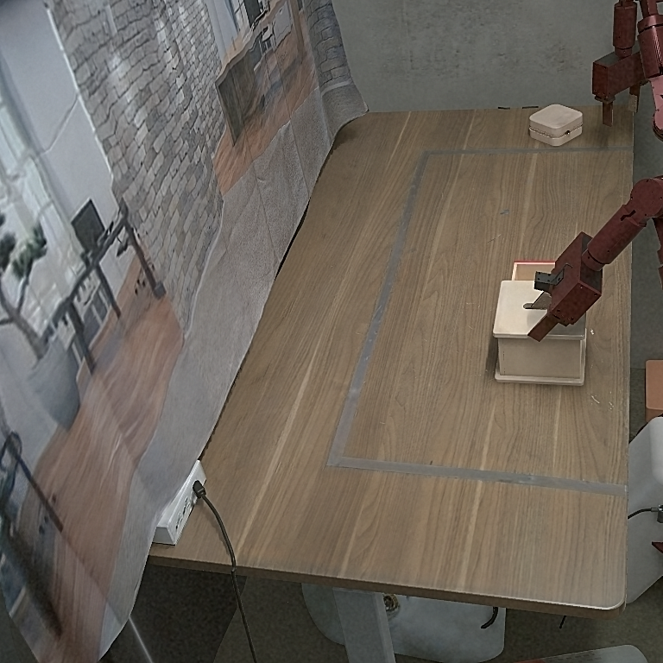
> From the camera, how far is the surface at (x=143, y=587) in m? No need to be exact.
Depth: 1.6 meters.
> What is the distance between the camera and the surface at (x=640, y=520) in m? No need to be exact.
2.1 meters, roughly.
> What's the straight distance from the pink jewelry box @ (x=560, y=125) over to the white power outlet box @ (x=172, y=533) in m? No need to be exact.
Roughly 1.4 meters in a straight line.
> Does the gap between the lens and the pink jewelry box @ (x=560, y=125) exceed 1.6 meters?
Yes
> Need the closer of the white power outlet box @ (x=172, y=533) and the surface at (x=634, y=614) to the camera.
The white power outlet box @ (x=172, y=533) is the nearer one.
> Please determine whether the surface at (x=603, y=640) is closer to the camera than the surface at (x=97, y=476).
No
